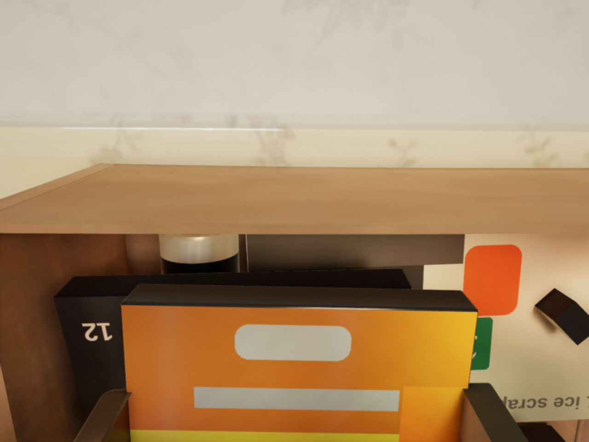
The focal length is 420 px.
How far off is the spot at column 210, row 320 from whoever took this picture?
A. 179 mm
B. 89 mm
B
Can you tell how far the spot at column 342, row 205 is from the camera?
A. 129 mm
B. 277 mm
A
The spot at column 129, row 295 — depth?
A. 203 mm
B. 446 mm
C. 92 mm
C
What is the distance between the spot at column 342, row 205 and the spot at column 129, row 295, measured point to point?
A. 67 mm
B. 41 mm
A
